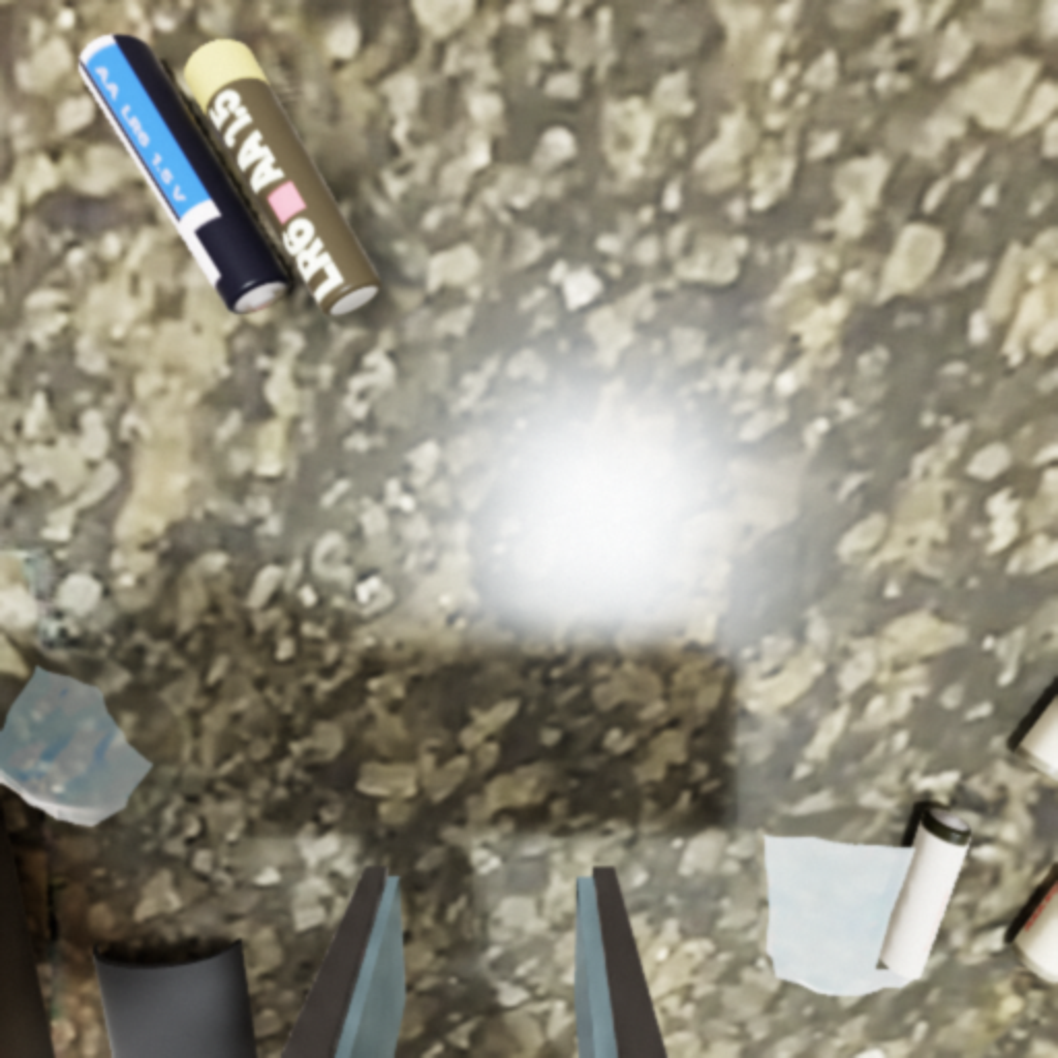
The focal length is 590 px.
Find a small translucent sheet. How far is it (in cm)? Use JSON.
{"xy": [50, 732], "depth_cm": 13.5}
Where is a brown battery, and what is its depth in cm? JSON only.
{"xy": [348, 275], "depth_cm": 11.4}
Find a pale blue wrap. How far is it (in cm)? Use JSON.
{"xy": [833, 926], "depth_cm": 14.7}
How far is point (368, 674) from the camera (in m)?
0.144
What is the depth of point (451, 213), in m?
0.124
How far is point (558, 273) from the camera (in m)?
0.127
